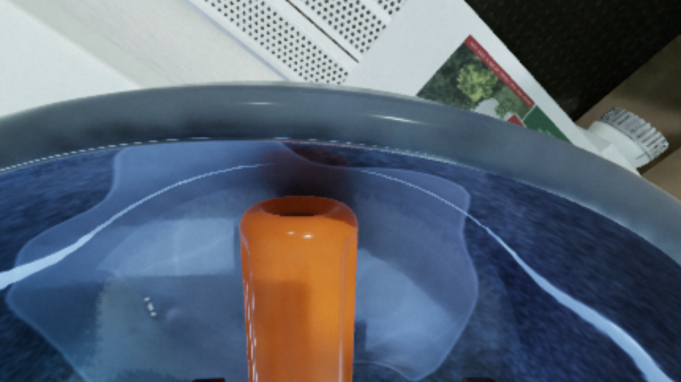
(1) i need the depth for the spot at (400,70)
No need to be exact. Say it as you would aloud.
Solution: ten inches
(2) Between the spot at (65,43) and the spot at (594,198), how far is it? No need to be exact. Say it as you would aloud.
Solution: five inches
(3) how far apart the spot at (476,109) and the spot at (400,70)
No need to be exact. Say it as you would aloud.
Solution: three inches
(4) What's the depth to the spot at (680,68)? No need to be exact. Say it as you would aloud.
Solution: twenty-seven inches
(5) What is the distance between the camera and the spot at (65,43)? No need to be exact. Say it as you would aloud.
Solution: three inches
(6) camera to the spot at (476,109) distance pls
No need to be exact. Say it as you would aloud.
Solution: eleven inches
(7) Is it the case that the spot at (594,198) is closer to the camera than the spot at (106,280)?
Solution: yes
